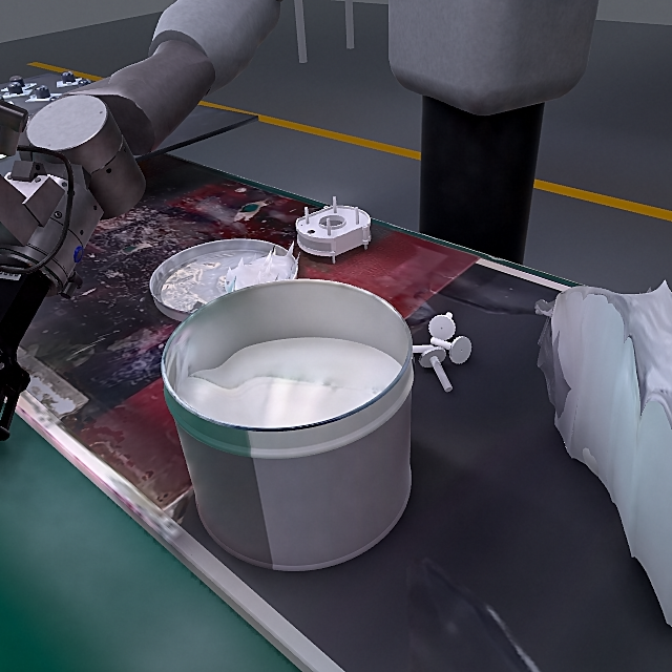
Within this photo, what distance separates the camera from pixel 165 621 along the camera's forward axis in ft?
1.057

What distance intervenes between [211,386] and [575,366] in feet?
0.690

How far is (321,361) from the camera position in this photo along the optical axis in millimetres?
374

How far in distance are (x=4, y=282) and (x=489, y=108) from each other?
446 millimetres

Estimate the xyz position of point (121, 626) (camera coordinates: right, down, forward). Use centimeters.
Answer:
(-11.0, 14.9, 32.1)

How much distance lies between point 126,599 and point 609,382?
0.281 metres

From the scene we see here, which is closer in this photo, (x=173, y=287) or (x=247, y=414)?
(x=247, y=414)

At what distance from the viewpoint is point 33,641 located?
0.317m

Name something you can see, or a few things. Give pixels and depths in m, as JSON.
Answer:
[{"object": "white serrated disc", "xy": [437, 328], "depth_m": 0.481}]

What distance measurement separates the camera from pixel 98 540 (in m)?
0.365

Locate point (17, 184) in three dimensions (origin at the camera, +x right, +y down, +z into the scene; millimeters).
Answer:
(-233, -111, 459)

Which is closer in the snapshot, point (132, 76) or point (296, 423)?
point (296, 423)

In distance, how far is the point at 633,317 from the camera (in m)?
0.329

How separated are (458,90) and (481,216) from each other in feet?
0.485

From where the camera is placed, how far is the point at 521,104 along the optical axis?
606 millimetres

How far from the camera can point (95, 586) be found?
0.341 metres

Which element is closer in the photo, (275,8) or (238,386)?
(238,386)

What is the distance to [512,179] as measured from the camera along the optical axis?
2.194 ft
